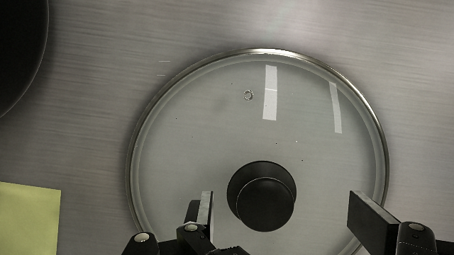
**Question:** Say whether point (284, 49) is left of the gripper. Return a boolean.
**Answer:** false

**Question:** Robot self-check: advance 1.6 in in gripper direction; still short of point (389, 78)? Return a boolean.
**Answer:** true

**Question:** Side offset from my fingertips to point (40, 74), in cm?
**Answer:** For point (40, 74): 19.4 cm left.

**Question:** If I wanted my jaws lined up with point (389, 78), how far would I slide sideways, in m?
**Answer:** 0.117 m right, approximately.

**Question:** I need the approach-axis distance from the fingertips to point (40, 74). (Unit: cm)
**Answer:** About 9.1 cm, forward only.

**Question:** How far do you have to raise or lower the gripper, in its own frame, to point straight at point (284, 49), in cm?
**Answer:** Move the gripper 9.6 cm up.

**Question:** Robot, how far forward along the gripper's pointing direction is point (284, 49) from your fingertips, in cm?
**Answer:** I'd say 8.0 cm.

